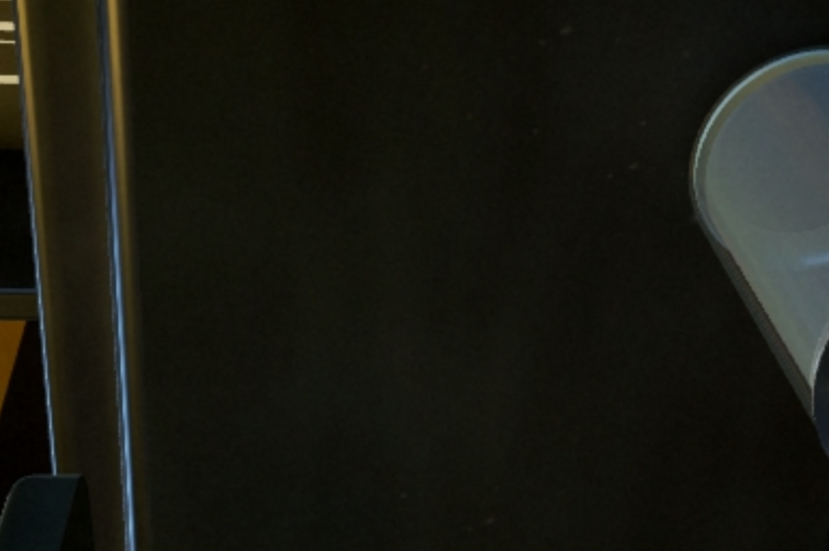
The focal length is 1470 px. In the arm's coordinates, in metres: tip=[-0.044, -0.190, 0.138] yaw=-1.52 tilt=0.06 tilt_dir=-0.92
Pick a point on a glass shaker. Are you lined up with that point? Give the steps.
Glass shaker: at (780, 218)
Going straight down, the gripper lands at: (385, 82)
Offset right in the picture ≈ 0.056 m
Offset up in the picture ≈ -0.004 m
Picture right, in the arm's axes = (cos(yaw), sin(yaw)) = (cos(-1.52), sin(-1.52)) = (0.051, -0.999)
Picture up, in the arm's axes = (-sin(yaw), cos(yaw)) = (0.999, 0.051)
Move = offset right × picture right + offset up × picture up = 0.056 × (0.051, -0.999) + (-0.004) × (0.999, 0.051) = (-0.001, -0.056) m
Target = tip + move = (-0.044, -0.190) + (-0.001, -0.056) = (-0.045, -0.246) m
Distance to move = √((-0.001)² + (-0.056)²) = 0.056 m
Lined up (within 0.02 m)? 0.056 ≥ 0.02, so no
